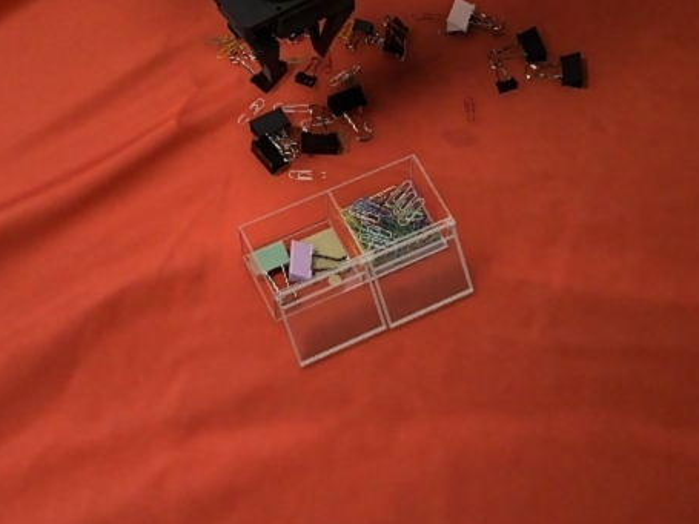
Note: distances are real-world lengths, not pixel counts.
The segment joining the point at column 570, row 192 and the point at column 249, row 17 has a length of 327 mm.
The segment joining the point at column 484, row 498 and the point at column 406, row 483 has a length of 60 mm.
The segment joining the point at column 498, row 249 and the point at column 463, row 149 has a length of 102 mm.
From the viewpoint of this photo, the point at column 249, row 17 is 1017 mm away.
